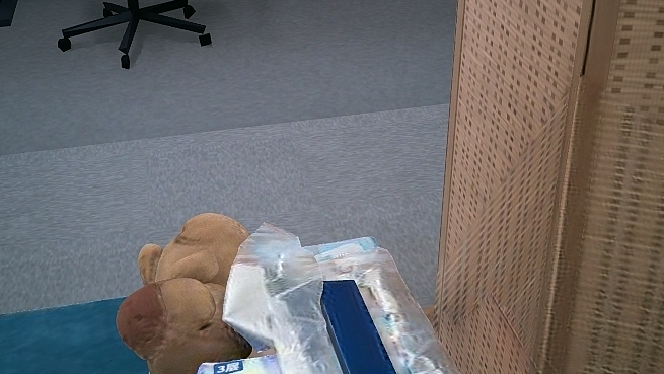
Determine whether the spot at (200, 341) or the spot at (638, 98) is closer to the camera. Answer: The spot at (200, 341)
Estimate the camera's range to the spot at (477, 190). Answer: ~1.73 m
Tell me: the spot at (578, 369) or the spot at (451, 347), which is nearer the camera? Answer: The spot at (578, 369)
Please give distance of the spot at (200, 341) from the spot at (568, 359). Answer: ~0.73 m
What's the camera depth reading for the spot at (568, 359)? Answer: ~1.50 m
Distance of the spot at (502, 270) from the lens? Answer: ~1.64 m
